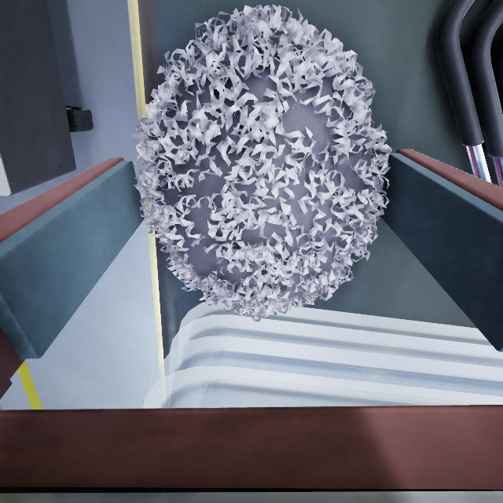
how should the end effector move to reach point (405, 9), relative to itself
1: left: 0.04 metres, down: 0.05 metres, forward: 0.01 metres
2: right: 0.04 metres, up: 0.05 metres, forward: 0.01 metres
3: right: 0.04 metres, down: 0.05 metres, forward: 0.01 metres
4: left: 0.04 metres, up: 0.05 metres, forward: 0.01 metres
2
Left of the end effector or right of it, where's point (159, 83)?
1: right
2: left
2
Depth estimate for point (159, 83), please.
1: 0.06 metres
2: 0.04 metres
3: 0.10 metres
3
